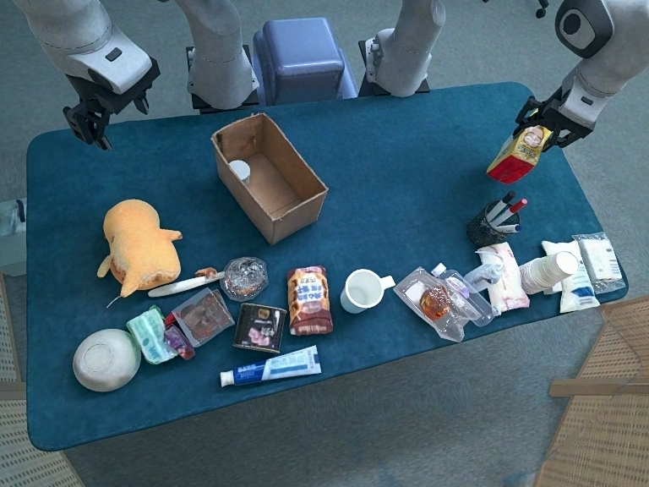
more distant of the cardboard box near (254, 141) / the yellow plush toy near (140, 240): cardboard box
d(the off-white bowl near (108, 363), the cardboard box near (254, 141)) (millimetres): 556
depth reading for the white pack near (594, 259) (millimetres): 982
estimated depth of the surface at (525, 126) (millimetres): 862
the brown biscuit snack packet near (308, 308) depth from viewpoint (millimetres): 818
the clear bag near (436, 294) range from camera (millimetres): 846
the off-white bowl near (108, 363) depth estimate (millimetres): 712
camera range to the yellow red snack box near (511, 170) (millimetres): 902
